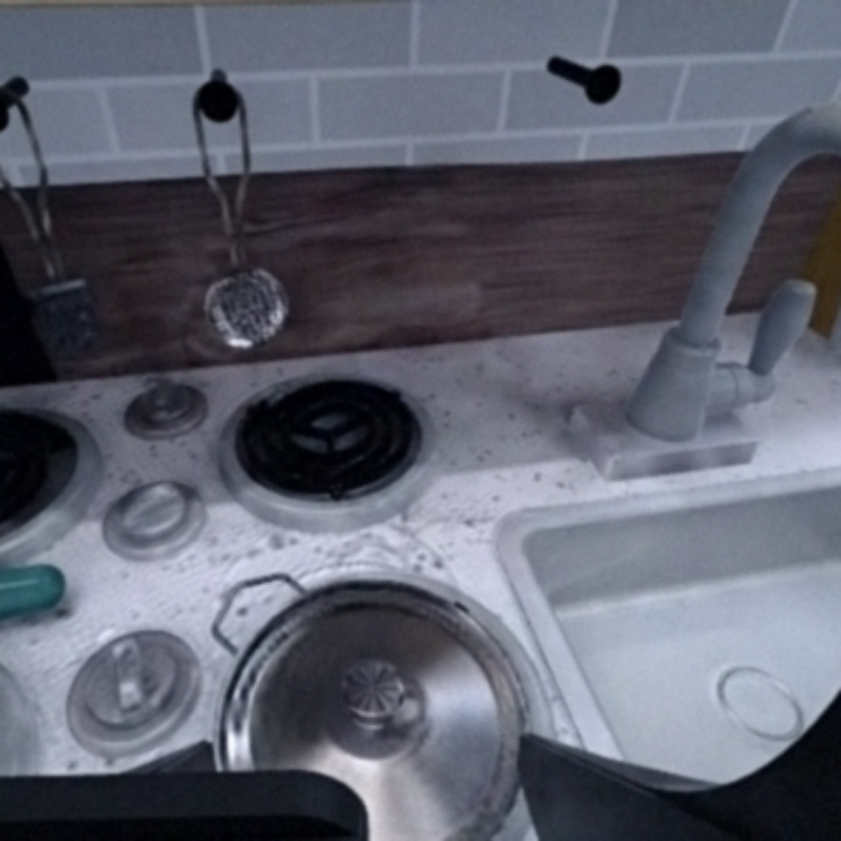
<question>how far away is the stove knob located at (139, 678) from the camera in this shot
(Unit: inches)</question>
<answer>The stove knob located at (139, 678) lies at roughly 10 inches from the camera.</answer>
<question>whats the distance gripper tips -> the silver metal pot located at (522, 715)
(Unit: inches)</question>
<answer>Distance from the fingertips to the silver metal pot located at (522, 715): 3 inches.</answer>
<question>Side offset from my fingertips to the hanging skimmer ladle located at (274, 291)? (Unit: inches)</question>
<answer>The arm's lateral step to align the jaws with the hanging skimmer ladle is 2 inches to the left.</answer>
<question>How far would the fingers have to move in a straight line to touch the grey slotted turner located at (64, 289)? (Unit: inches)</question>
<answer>Straight-line range from the fingertips to the grey slotted turner: 12 inches.</answer>
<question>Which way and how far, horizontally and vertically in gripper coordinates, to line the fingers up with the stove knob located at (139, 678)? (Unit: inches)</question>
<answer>The alignment correction needed for the stove knob located at (139, 678) in the end effector's frame is 3 inches to the left and 2 inches down.</answer>
